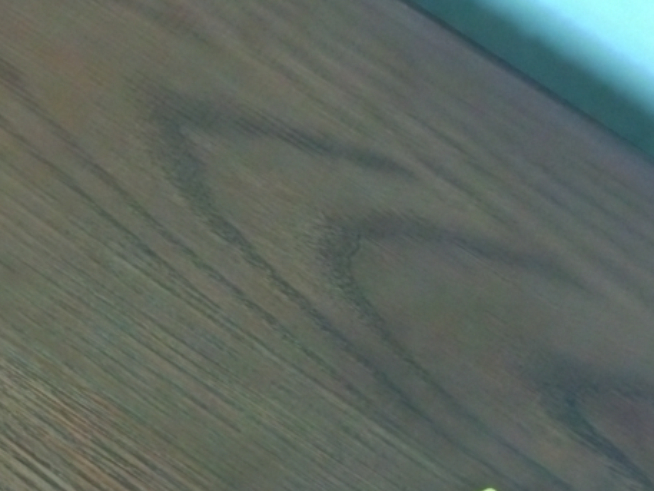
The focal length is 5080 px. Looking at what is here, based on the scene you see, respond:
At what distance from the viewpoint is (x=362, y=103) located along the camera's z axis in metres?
2.081

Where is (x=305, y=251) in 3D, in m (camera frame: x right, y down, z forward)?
(-0.009, 0.002, 2.048)

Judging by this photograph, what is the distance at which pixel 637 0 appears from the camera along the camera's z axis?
2.124 m

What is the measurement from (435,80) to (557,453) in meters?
0.177

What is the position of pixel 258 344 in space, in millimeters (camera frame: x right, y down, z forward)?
(-27, 39, 2028)

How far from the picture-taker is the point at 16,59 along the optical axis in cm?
209.5

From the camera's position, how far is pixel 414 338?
2028 mm

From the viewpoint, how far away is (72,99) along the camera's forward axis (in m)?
2.085

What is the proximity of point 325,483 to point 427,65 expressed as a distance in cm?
19.5

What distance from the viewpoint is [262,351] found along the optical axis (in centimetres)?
202.7

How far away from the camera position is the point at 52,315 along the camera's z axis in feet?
6.683

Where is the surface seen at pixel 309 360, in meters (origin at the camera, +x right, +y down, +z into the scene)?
(-0.007, 0.046, 2.024)

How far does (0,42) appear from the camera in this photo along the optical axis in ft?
6.888

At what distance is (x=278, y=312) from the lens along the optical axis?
80.12 inches
